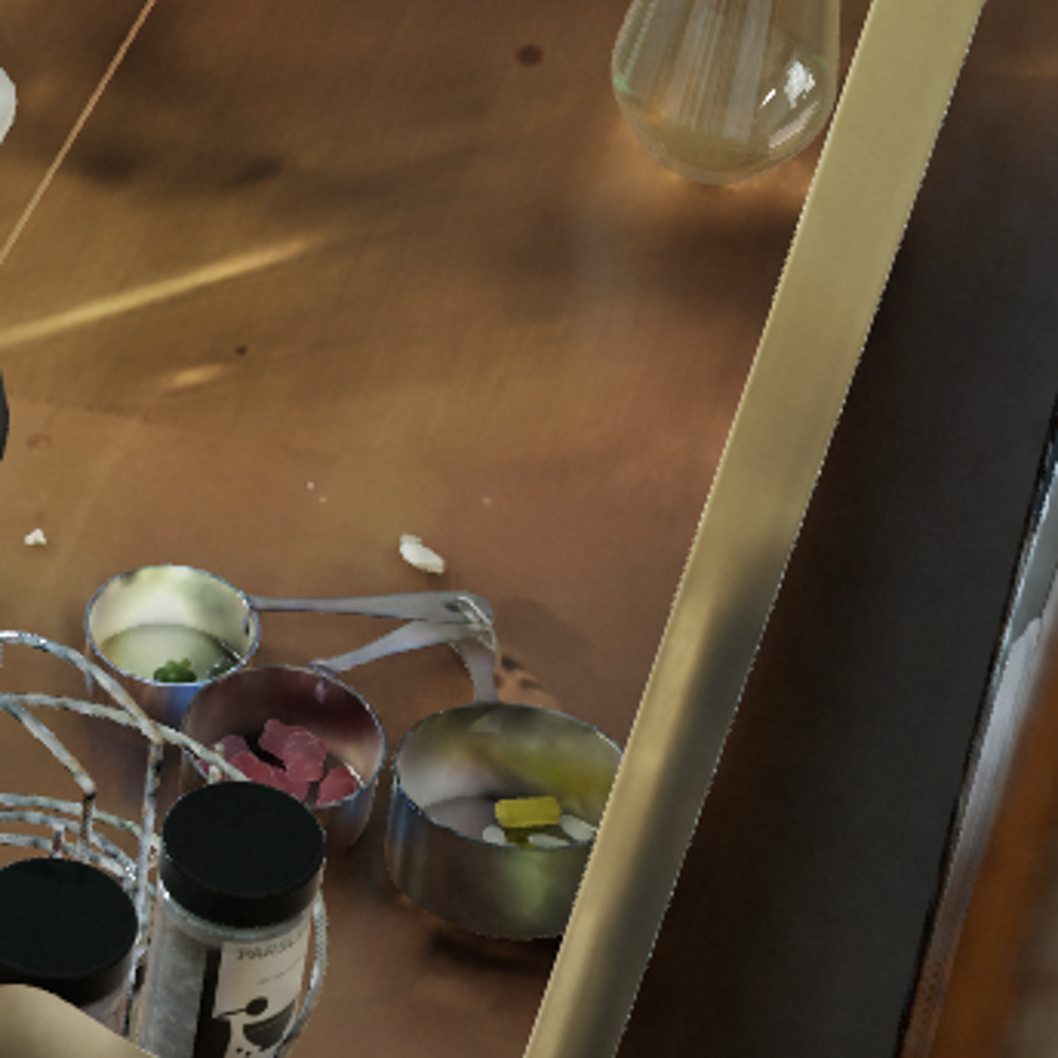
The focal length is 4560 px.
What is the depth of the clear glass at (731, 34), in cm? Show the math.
Real span ≈ 8.9 cm
Edge pixels: (618, 31), (839, 38)
Span in pixels = √((839 − 618)² + (38 − 31)²) = 221 px
Depth = focal length × real span / span in pixels = 4560 × 8.9 / 221 = 183.6 cm
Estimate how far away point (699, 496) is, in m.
1.727
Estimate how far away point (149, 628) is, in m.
1.633
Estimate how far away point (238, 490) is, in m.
1.699
